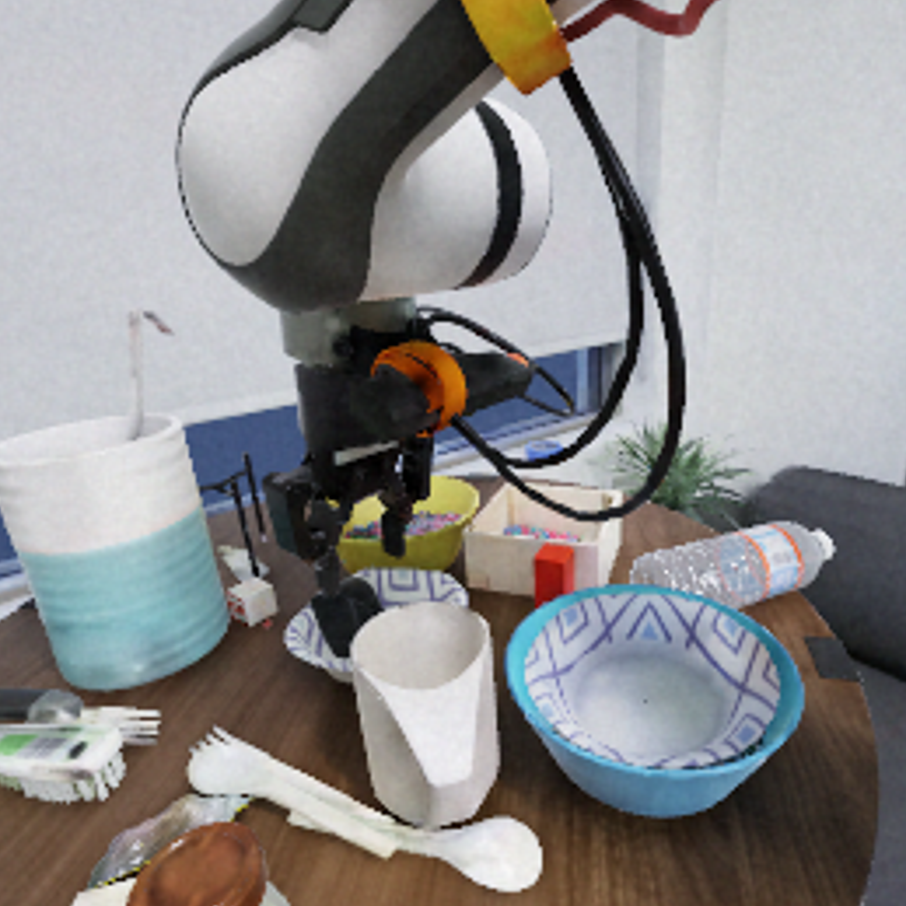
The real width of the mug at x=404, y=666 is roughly 3.0 inches.
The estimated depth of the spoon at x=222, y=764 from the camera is 14.9 inches.
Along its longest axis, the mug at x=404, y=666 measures 4.9 inches.
